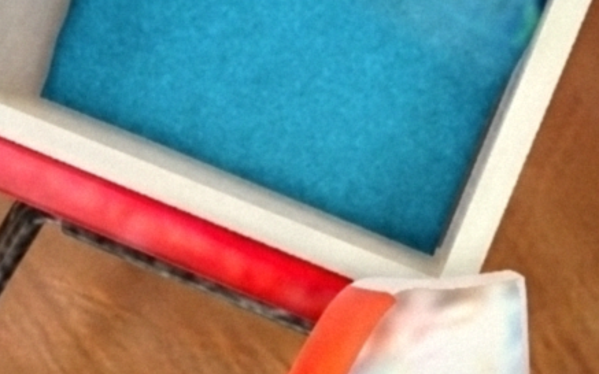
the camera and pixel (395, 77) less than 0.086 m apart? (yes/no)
No

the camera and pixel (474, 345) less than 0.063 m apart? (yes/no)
No

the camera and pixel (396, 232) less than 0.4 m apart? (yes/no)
Yes

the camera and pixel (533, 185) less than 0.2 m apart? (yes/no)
No

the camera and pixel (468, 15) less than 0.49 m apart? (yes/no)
Yes

